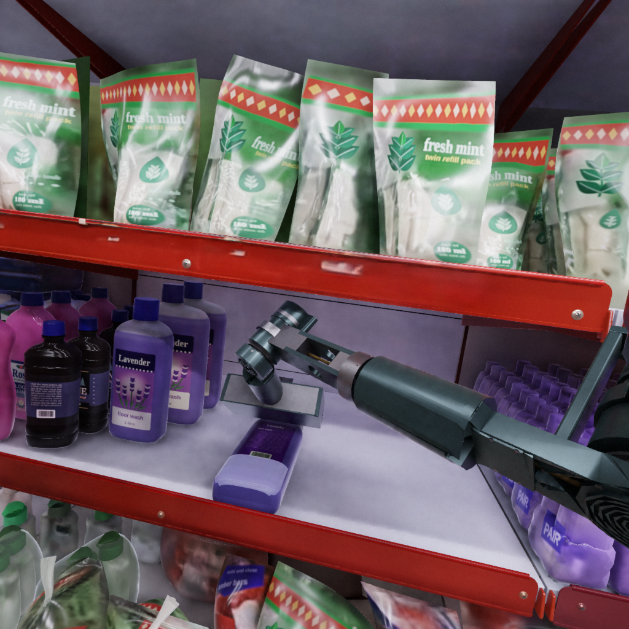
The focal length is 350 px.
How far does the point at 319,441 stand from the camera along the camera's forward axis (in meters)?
0.660

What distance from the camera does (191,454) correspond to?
0.572 metres

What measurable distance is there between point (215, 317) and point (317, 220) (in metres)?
0.357

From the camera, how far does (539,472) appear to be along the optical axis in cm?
21.4

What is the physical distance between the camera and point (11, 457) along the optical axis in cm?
48.2

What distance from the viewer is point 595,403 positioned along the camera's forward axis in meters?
0.239

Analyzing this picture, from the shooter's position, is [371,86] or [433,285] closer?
[433,285]

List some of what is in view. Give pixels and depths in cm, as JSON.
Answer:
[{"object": "green refill pack", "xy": [156, 180], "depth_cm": 42.6}, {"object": "fallen purple cleaner bottle", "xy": [245, 476], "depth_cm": 44.9}]

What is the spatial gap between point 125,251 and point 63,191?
5.67 inches

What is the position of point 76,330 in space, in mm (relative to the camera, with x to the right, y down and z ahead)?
(-436, 29, 645)

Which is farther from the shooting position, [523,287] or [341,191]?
[341,191]

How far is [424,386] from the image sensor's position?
10.19 inches

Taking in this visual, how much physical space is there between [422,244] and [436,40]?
449 millimetres

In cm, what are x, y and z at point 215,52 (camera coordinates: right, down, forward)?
(-19.9, -52.5, 70.6)

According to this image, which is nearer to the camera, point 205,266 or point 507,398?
point 205,266

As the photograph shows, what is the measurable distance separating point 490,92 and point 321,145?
18.7cm

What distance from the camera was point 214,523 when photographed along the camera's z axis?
1.469 feet

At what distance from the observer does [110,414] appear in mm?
585
